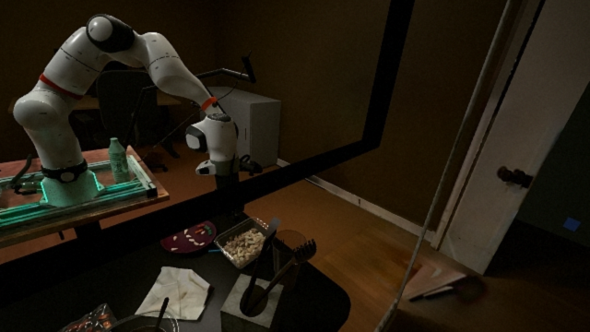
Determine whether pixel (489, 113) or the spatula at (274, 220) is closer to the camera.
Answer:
the spatula at (274, 220)
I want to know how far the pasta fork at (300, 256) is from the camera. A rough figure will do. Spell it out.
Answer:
two feet
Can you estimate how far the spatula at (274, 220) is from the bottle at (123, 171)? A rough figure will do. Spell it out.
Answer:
three feet
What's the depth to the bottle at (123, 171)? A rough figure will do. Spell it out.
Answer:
four feet
